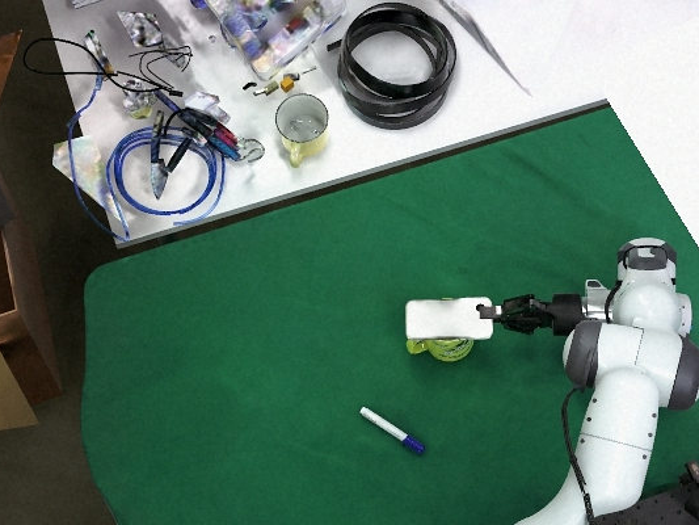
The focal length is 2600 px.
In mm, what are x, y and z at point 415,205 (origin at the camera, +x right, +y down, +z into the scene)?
(118, -102, 4663)

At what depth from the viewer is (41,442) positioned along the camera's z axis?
5328mm

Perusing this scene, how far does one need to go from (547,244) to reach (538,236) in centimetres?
2.2

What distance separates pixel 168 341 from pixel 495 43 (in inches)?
32.52

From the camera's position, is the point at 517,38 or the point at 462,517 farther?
the point at 517,38

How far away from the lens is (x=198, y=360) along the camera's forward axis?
180.00 inches

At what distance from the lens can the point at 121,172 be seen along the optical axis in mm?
4745

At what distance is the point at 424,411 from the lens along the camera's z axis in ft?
14.848

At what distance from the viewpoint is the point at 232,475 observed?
4.496m

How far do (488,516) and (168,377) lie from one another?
2.009 ft

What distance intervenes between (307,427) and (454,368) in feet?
0.911

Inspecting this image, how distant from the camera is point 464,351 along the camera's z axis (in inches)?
178.56

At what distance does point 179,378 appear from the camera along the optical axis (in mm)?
4558

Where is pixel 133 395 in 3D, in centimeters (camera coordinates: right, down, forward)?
(-38.0, 23.3, 455.3)

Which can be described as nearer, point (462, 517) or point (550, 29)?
point (462, 517)

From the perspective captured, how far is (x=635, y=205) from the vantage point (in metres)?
4.636
